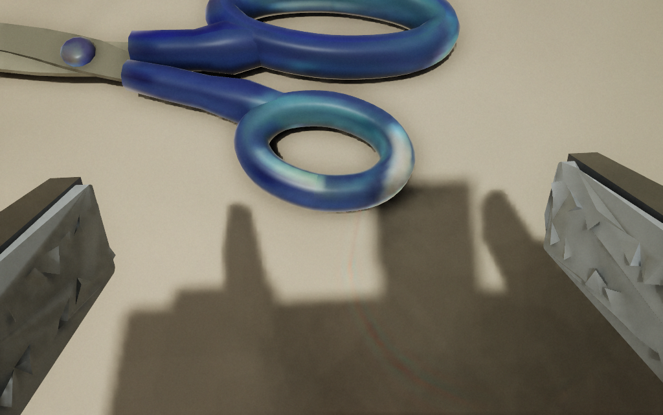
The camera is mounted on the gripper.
**I need the offset from my fingertips to the spot at pixel (384, 224) along my own left/right, up/down and forward/back axes.**
Move 0.02 metres to the right, 0.03 metres down and 0.06 metres forward.

**I need the offset from my fingertips to the blue handled scissors located at (419, 46) along my own left/right, up/down and forward/back axes.**
Move 0.03 metres to the right, 0.01 metres up and 0.09 metres forward.

**I need the offset from my fingertips to the spot at pixel (234, 307) along my own left/right, up/down and forward/back axes.**
Move 0.03 metres to the left, 0.05 metres down and 0.05 metres forward.

